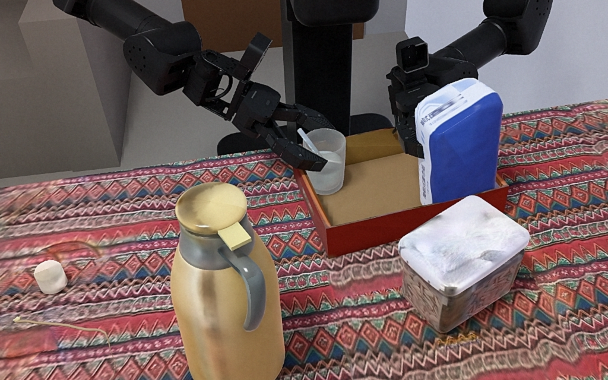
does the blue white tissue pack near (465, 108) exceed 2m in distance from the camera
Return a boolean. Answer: false
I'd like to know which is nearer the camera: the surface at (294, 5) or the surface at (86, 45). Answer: the surface at (294, 5)
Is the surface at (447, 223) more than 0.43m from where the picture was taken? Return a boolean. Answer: true
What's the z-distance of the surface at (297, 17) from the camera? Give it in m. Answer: 1.25m
